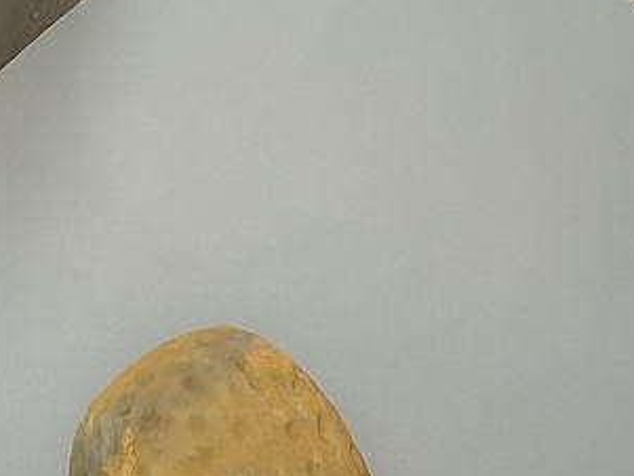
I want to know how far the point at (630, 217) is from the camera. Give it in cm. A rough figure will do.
33

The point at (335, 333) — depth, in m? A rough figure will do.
0.26

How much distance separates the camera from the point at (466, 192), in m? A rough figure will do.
0.31

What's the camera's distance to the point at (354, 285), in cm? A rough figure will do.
27

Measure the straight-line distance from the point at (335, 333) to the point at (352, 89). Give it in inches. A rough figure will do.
6

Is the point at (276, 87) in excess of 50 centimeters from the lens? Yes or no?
no

